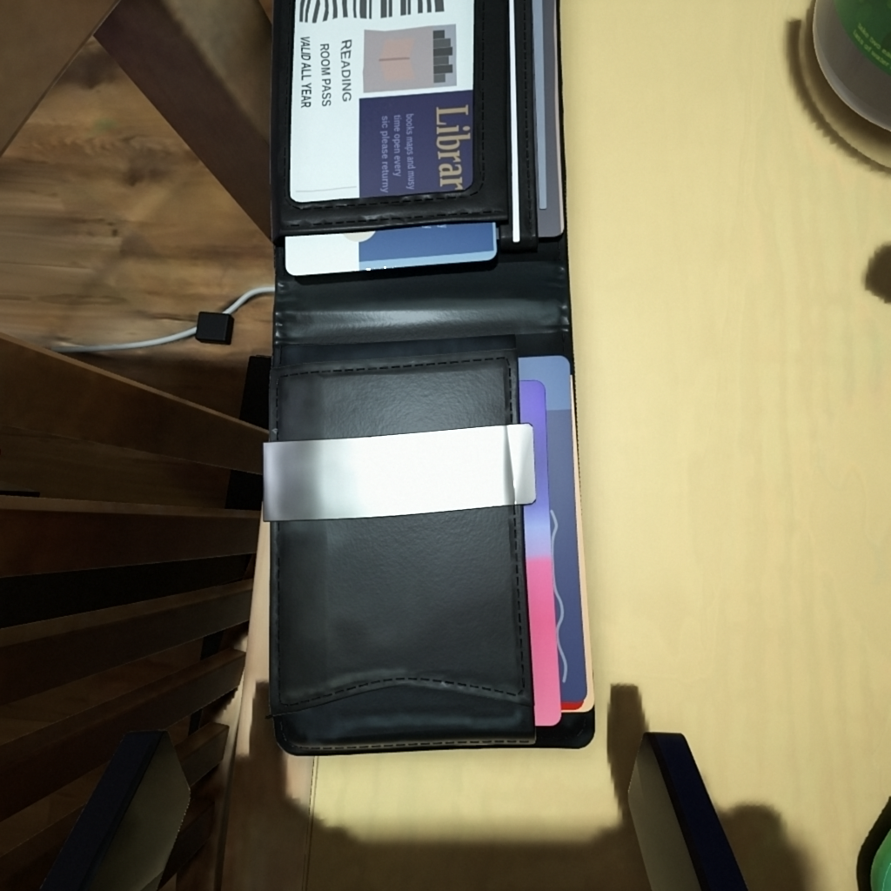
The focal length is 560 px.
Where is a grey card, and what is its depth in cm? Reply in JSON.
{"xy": [547, 226], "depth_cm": 15.0}
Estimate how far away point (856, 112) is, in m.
0.161
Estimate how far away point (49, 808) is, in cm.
88.1
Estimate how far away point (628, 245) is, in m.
0.158
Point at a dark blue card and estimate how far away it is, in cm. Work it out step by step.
Location: (557, 393)
Edge pixels: (543, 356), (562, 702)
Apparent size = sqrt((562 - 543)^2 + (702 - 356)^2) = 347 px
Physical size: about 8.5 cm
Distance = focal length * physical size / apparent size = 560 * 8.5 / 347 = 13.7 cm
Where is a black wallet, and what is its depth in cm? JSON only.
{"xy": [429, 477], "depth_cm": 13.7}
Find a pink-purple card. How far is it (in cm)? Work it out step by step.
Location: (545, 696)
Edge pixels: (530, 380), (548, 725)
Apparent size = sqrt((548 - 530)^2 + (725 - 380)^2) = 345 px
Physical size: about 8.4 cm
Distance = focal length * physical size / apparent size = 560 * 8.4 / 345 = 13.6 cm
